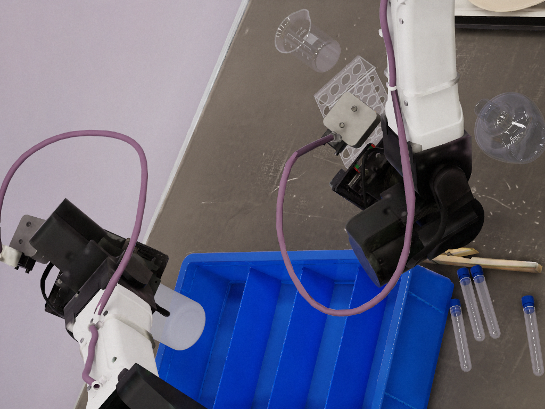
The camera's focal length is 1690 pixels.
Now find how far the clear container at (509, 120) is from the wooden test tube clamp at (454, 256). 0.16 m
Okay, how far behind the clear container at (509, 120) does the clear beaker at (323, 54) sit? 0.29 m
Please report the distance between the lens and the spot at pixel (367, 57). 2.05 m
